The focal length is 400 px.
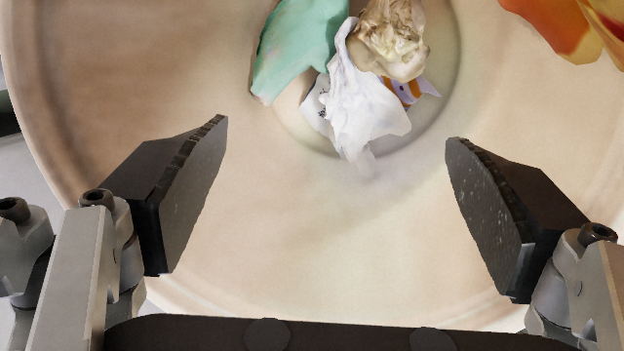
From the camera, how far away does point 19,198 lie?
2.65 inches

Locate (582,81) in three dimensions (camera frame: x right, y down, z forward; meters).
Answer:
(0.120, -0.042, 0.176)

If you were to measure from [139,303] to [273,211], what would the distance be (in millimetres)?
223

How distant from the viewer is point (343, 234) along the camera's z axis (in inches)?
11.51

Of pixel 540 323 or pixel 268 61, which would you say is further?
pixel 268 61

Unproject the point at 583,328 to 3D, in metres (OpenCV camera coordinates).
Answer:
(0.038, 0.021, 0.056)

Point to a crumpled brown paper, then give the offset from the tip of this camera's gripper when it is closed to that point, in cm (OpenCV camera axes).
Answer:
[381,46], offset (3.9, -7.4, 13.6)

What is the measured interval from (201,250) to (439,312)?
0.441 ft

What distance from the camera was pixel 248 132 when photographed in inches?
14.26

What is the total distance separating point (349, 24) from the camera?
303 millimetres

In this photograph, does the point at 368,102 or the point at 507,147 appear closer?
the point at 507,147

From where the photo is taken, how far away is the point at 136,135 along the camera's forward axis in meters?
0.233

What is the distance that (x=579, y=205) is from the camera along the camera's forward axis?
0.540 feet

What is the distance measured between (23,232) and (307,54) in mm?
301

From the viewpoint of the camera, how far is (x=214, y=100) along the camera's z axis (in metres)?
0.325

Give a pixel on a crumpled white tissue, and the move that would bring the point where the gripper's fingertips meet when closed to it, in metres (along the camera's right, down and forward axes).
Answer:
[365, 100], offset (0.037, -0.049, 0.203)

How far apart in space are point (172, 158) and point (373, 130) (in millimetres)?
279

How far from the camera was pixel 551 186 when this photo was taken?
90 millimetres

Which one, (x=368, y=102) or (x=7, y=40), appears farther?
(x=368, y=102)
